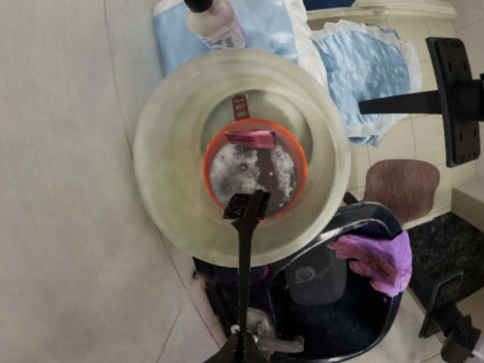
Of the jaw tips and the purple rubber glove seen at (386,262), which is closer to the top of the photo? The purple rubber glove seen at (386,262).
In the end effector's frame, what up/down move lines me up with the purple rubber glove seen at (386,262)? 7.7 cm down.
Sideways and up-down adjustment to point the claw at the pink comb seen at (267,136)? 2.3 cm to the right, 14.3 cm up.
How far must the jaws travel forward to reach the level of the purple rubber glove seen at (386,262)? 25.1 cm.
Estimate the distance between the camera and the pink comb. 25.7 cm.
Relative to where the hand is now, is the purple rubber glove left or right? Right.
